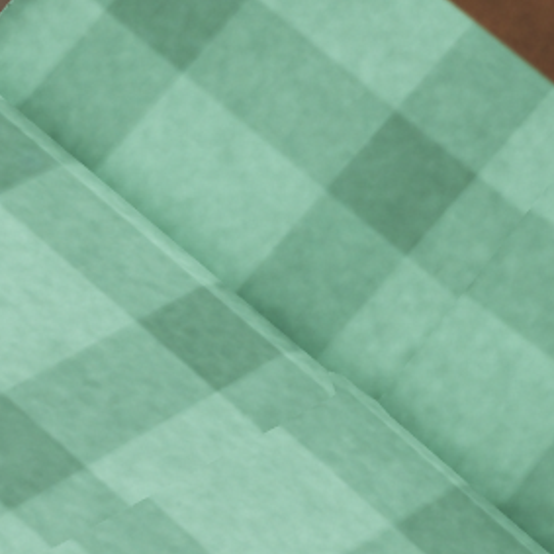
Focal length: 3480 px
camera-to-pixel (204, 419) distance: 42.9 cm
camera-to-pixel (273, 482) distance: 42.5 cm
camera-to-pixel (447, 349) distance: 44.6 cm
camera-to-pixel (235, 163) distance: 45.8 cm
